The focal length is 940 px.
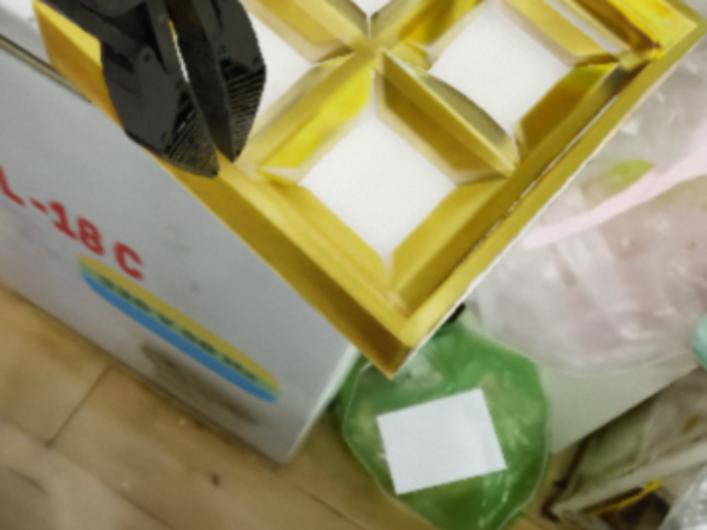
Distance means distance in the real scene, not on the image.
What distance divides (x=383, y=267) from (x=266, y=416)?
2.285 feet

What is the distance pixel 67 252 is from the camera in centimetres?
105.6

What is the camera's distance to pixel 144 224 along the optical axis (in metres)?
0.856

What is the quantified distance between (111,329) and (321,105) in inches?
31.02

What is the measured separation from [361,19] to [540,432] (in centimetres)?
81.4

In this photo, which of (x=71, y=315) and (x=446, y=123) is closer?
(x=446, y=123)

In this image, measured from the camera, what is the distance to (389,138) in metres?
0.537

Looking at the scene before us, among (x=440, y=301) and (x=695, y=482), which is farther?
(x=695, y=482)

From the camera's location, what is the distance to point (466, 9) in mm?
564

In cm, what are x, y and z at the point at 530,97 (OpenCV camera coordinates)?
(10.6, -10.0, 56.3)

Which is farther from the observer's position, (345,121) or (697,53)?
(697,53)

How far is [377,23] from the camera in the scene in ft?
1.806

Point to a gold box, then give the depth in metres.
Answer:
(359, 319), 0.456 metres

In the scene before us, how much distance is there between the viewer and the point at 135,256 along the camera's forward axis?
3.084 ft

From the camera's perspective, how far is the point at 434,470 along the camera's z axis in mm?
1155

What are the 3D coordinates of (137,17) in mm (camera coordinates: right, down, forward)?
(-86, -99, 370)

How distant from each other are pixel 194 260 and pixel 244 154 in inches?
14.87

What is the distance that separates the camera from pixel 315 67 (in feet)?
1.780
